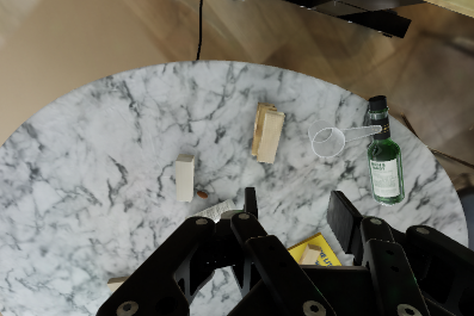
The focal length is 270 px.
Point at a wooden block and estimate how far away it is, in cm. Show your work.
Position in the image: (265, 146)
Edges: (264, 162), (276, 110)
Apparent span = sqrt((276 - 264)**2 + (162 - 110)**2) = 53 px
Real span ~ 7.7 cm
Distance from the camera = focal length * real span / apparent span = 270 * 7.7 / 53 = 39.2 cm
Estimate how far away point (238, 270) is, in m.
0.12
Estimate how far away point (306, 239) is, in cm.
52.3
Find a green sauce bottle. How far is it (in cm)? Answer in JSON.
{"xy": [383, 180], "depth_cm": 41.3}
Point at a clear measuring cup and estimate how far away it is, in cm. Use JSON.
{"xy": [322, 141], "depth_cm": 43.0}
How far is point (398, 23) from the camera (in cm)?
88.1
